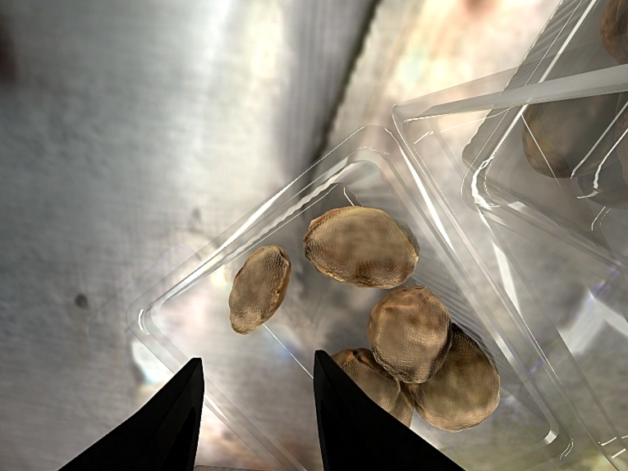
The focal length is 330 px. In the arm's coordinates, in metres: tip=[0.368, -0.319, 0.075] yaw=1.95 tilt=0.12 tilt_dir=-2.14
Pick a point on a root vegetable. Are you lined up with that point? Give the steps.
Root vegetable: pixel (263, 294)
Going straight down, the gripper lands at: (266, 312)
Error right in the image ≈ 0.000 m
Error up in the image ≈ 0.010 m
Image right, in the arm's axes = (cos(yaw), sin(yaw)) = (cos(1.95), sin(1.95)) = (-0.370, 0.929)
Image up, in the arm's axes = (-sin(yaw), cos(yaw)) = (-0.929, -0.370)
Move = error right × image right + error up × image up = 0.000 × (-0.370, 0.929) + 0.010 × (-0.929, -0.370) = (-0.009, -0.004) m
Goal = tip + move = (0.368, -0.319) + (-0.009, -0.004) = (0.359, -0.323) m
Length of the move = √((-0.009)² + (-0.004)²) = 0.010 m
Lined up (within 0.02 m)? 0.010 < 0.02, so yes
